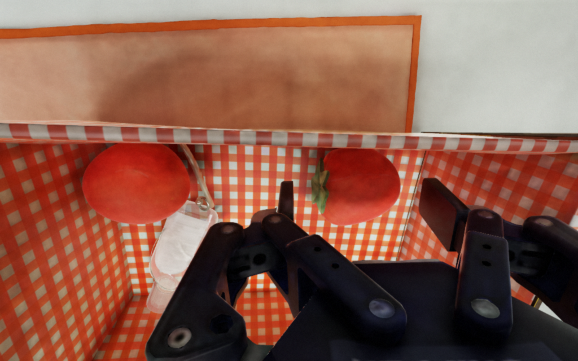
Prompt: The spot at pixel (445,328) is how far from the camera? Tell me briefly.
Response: It's 7.5 cm away.

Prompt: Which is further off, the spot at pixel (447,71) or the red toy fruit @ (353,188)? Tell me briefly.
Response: The spot at pixel (447,71) is the more distant one.

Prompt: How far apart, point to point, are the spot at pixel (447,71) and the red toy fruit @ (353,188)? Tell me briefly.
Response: It comes to 11.4 cm.

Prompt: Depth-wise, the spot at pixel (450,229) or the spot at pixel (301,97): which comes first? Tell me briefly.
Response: the spot at pixel (450,229)

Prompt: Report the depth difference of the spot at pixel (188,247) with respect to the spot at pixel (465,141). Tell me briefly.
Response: By about 8.9 cm.

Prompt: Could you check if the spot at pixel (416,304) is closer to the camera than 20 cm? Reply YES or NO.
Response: YES

